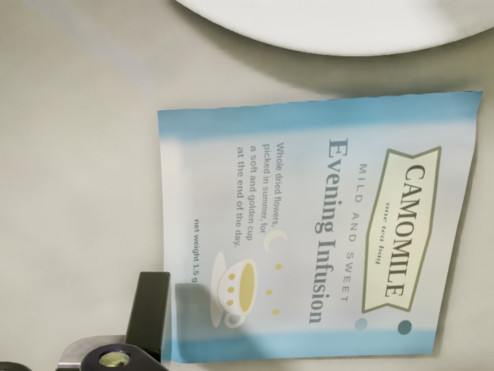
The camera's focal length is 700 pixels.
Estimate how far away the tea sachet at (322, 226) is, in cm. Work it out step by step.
True size ≈ 7.3 cm
Edges: (163, 234), (458, 221)
Apparent size = sqrt((458 - 163)^2 + (234 - 221)^2) = 295 px
Depth = focal length * true size / apparent size = 700 * 7.3 / 295 = 17.3 cm
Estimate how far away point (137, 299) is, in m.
0.144
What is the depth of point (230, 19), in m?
0.133
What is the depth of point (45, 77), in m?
0.149
